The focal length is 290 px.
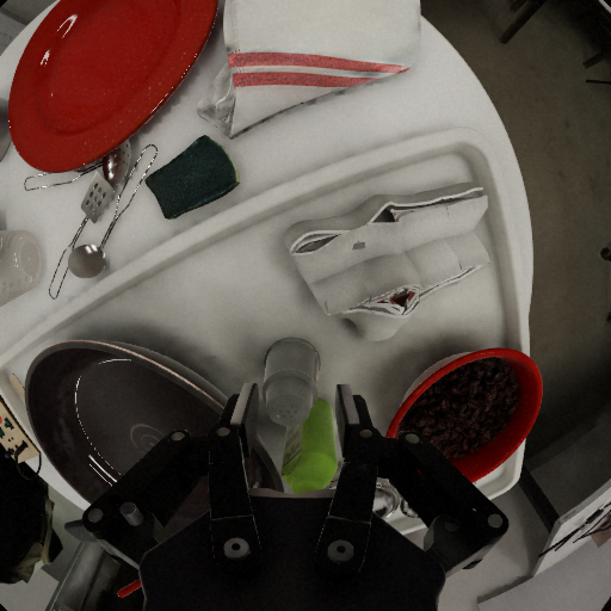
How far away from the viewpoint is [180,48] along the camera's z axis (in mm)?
156

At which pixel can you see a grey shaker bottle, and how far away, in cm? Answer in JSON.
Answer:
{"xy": [295, 369], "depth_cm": 20.0}

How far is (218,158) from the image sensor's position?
0.190m

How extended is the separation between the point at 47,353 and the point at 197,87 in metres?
0.261

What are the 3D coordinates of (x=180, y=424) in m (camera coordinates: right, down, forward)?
(-0.128, 0.122, 0.267)

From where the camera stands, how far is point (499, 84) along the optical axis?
0.734 metres

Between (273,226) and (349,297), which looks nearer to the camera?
(349,297)

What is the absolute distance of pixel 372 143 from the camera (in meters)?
0.199

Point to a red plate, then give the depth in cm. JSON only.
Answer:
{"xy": [91, 54], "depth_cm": 15.7}

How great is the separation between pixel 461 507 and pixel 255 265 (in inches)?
7.94

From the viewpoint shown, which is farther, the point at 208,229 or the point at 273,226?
the point at 273,226

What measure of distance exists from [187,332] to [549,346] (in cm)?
153.0

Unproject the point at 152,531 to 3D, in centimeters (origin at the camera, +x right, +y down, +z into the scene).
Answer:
(-4.7, 7.0, 6.3)

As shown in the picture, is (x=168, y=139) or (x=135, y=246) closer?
(x=168, y=139)

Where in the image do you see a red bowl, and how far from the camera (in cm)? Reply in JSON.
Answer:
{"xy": [520, 424], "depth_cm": 22.2}

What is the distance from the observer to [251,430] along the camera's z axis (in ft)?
0.428

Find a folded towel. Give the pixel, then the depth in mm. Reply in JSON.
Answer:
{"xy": [350, 273], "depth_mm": 198}

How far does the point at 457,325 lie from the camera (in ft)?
0.782

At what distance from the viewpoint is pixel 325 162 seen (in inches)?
8.06

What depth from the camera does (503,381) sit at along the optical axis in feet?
0.728

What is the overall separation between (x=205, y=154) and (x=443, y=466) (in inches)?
9.11

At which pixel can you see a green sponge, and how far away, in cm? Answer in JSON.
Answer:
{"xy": [183, 189], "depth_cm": 19.5}
